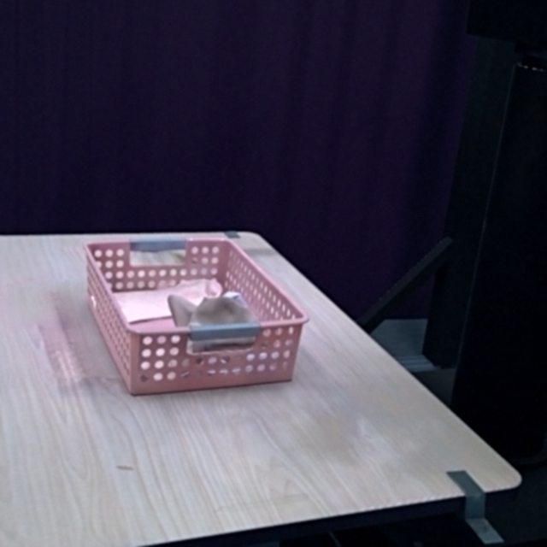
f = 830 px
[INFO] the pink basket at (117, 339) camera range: 0.94 m.
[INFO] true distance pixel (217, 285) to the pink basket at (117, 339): 0.24 m.
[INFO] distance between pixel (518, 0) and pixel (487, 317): 0.45 m.
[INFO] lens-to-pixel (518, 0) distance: 1.13 m.
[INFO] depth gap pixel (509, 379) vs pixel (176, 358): 0.35 m.
